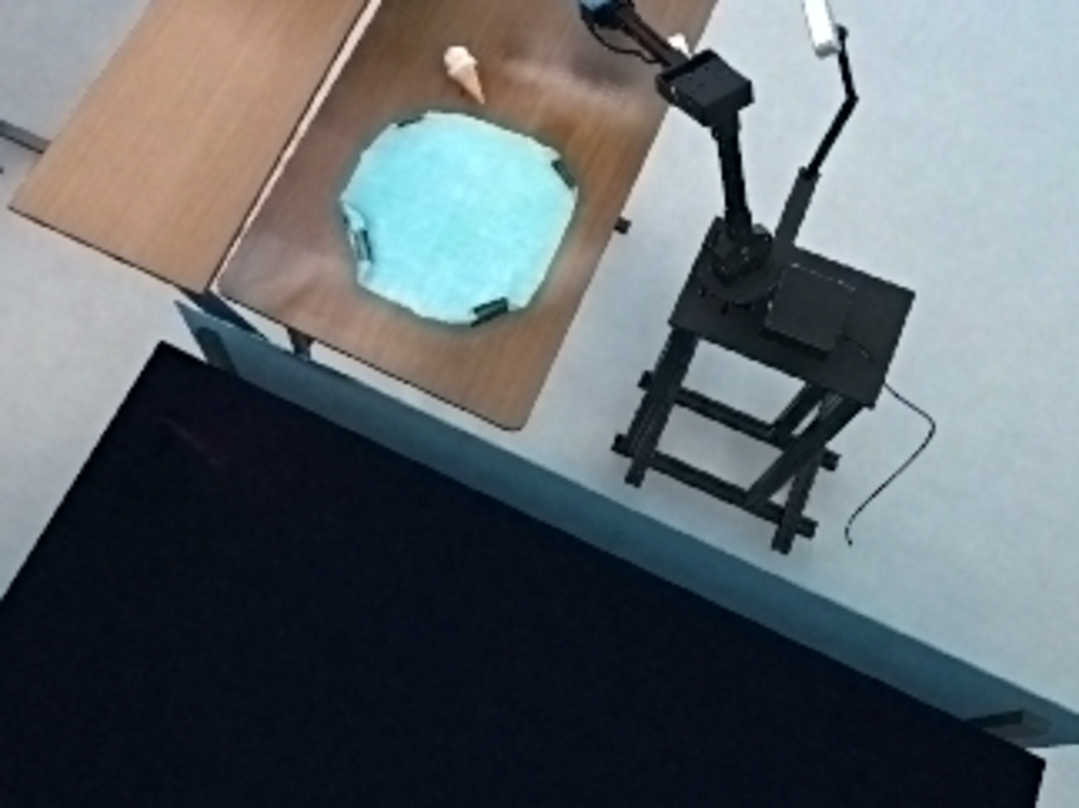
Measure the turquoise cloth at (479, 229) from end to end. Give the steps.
Real size ≈ 30.9 cm
Endpoints: (354, 172), (550, 261)
Apparent size = √((550 − 354)² + (261 − 172)²) = 215 px
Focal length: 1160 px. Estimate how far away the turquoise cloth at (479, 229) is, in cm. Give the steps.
Depth = focal length × real size / apparent size = 1160 × 30.9 / 215 = 166.7 cm
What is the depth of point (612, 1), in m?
1.492
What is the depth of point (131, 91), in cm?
160.4
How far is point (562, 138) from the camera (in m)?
1.685
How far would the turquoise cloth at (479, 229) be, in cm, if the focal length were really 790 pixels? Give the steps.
Depth = focal length × real size / apparent size = 790 × 30.9 / 215 = 113.5 cm
